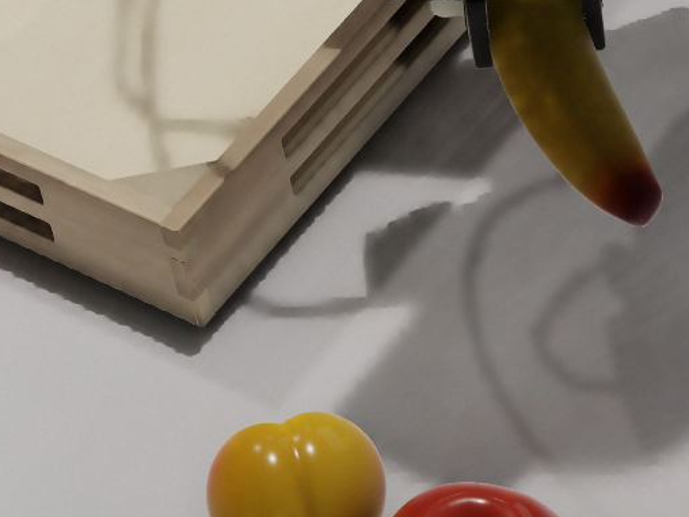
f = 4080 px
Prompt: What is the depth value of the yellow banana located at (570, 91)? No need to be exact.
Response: around 1.4m

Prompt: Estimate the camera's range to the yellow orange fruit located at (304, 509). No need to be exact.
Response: around 1.4m

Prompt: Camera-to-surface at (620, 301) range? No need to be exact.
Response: around 1.5m

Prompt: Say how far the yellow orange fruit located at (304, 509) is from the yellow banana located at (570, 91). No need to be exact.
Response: around 0.2m

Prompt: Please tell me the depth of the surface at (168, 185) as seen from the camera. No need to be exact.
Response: around 1.5m

